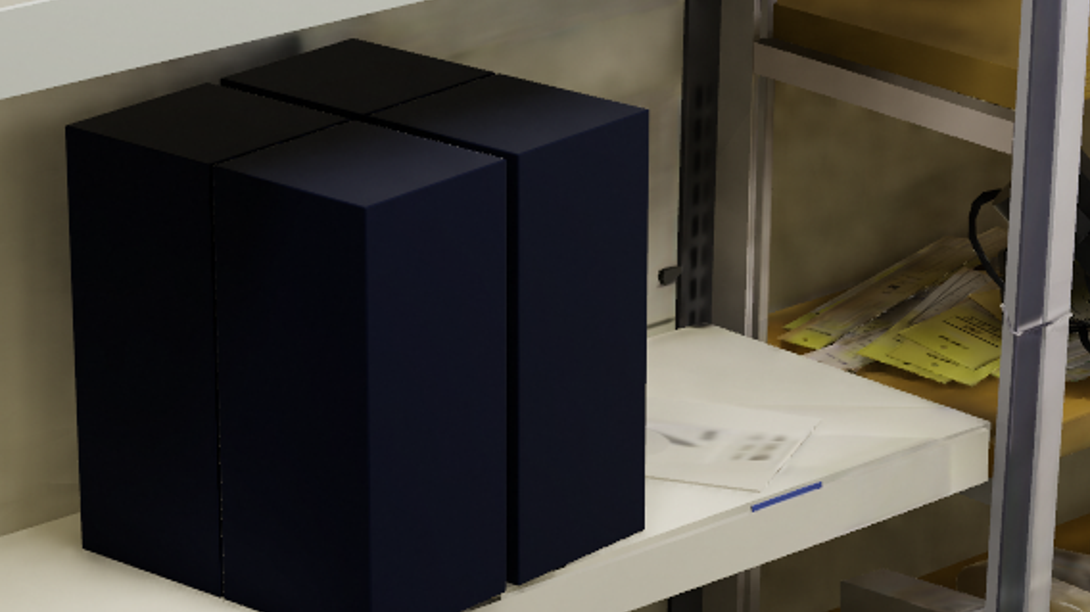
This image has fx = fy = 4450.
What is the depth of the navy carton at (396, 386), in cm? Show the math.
Real span ≈ 18.3 cm
Opposite edges: (219, 386), (506, 386)
Span in pixels = 506 − 219 = 287 px
Distance from the camera = focal length × real span ÷ span in pixels = 4450 × 18.3 ÷ 287 = 283.7 cm
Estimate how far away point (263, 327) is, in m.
2.79
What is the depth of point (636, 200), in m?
2.90
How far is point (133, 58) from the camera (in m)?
2.57
